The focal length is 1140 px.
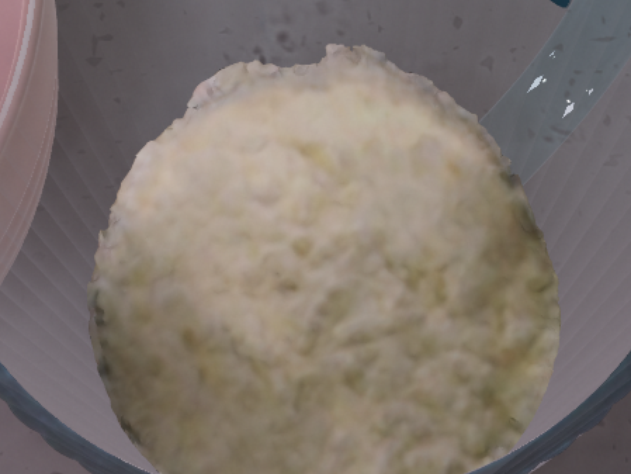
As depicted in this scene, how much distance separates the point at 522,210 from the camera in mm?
175

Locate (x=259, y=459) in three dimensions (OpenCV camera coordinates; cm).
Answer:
(-0.8, 3.1, 16.0)

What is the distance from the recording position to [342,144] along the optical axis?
6.78 inches

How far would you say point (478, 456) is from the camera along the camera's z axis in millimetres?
157

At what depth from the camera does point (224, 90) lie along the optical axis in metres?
0.17

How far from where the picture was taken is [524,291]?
16.9cm

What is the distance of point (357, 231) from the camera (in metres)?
0.17

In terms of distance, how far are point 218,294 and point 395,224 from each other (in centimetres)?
2.8

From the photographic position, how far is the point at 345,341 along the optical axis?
0.17m

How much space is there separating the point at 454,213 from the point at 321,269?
2.2 centimetres

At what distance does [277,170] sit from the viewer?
0.564 ft

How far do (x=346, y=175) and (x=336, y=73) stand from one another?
16 mm

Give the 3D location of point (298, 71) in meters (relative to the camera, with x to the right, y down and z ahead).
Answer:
(-0.003, -0.026, 0.176)

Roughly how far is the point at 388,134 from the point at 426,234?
0.02m
